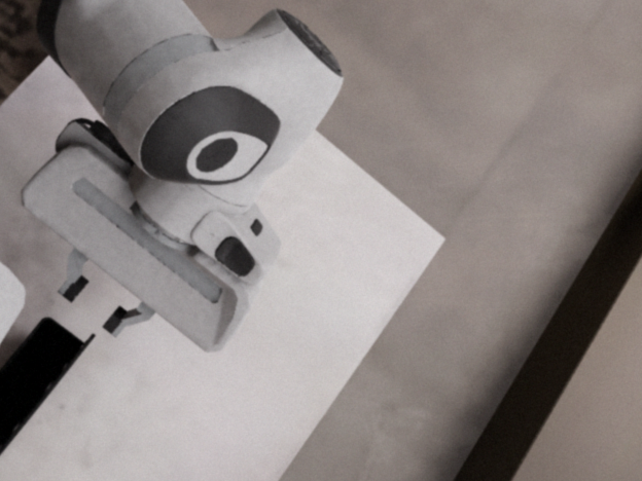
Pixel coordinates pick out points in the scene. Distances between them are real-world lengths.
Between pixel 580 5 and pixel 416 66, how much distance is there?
40.0 centimetres

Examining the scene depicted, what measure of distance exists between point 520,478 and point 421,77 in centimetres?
71.5

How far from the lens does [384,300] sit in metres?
1.201

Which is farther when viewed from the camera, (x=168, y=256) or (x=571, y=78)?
(x=571, y=78)

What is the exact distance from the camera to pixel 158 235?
3.155 ft

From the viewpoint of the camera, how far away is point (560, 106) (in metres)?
2.310

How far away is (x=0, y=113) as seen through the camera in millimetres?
1116

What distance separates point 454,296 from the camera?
6.928 ft

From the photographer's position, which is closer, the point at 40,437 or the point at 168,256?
the point at 168,256

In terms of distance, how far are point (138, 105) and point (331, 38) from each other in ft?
4.503

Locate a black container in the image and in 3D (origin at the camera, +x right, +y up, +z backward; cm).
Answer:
(48, 338), at (-22.3, -8.1, -104.1)

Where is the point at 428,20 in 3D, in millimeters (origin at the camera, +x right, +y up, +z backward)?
(192, 395, -2257)

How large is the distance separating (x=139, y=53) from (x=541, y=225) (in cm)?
147.5

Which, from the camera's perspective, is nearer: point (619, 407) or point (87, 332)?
point (87, 332)

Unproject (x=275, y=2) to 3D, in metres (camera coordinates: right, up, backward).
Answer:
(-0.078, 0.405, -2.150)

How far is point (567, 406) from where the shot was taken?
6.716 feet

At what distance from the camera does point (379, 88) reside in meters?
2.176

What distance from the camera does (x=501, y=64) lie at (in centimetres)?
228.9
